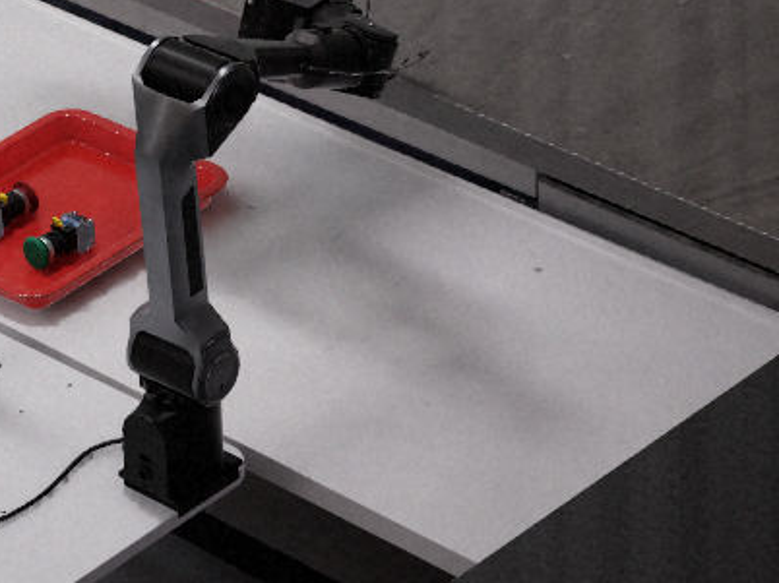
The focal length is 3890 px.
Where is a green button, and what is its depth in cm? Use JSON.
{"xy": [61, 233], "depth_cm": 405.2}
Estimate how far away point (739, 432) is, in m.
3.560
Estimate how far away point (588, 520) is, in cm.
345.8
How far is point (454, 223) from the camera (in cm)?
407.8
